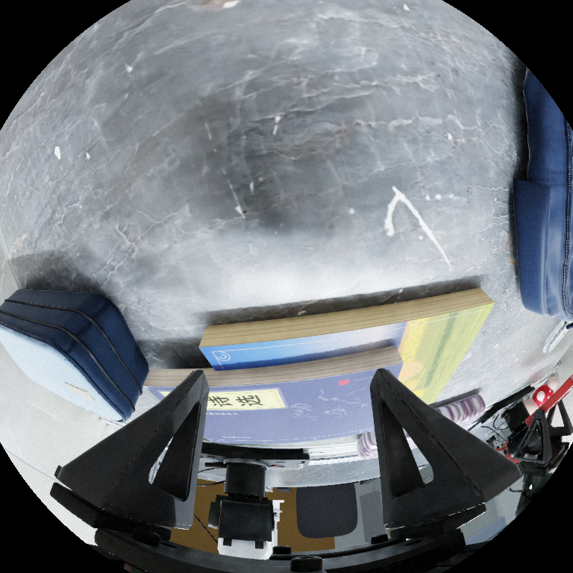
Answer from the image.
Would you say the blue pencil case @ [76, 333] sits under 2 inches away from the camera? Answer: No.
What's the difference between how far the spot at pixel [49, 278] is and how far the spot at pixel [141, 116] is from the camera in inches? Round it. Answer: 2
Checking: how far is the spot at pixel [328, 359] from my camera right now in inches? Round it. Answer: 5
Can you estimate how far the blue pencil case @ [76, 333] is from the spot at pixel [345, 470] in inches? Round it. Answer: 22
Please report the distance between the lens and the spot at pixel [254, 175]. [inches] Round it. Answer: 4
